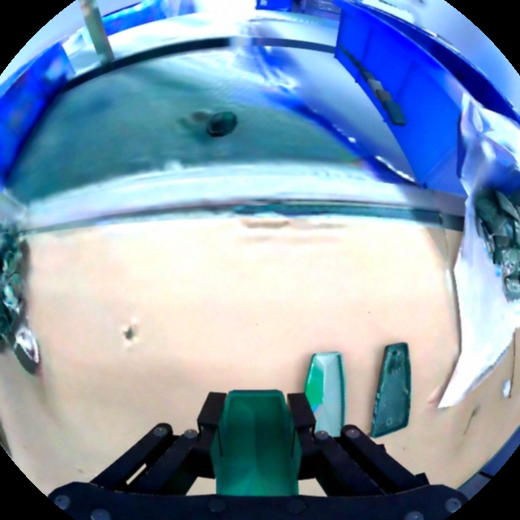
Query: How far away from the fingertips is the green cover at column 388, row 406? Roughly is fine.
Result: From the end effector fingertips to the green cover at column 388, row 406 it is 0.13 m.
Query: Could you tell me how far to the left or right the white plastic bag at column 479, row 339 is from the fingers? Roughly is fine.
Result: Taken left-right from the claw, the white plastic bag at column 479, row 339 is located 0.24 m right.
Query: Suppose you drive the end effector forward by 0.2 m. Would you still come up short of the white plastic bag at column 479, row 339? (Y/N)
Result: N.
